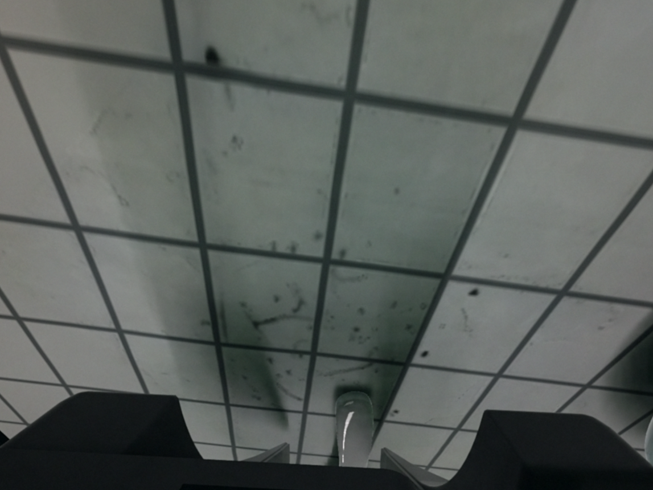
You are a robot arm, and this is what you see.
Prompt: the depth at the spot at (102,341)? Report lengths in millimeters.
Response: about 114 millimeters

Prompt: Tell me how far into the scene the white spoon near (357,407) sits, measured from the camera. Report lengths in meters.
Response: about 0.116 meters

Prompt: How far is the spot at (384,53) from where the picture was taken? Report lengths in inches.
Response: about 2.1 inches

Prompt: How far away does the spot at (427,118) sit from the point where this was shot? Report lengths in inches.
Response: about 2.3 inches

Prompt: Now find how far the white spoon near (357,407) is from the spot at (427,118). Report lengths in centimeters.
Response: about 11.6 centimeters

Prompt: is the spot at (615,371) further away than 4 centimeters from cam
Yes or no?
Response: yes

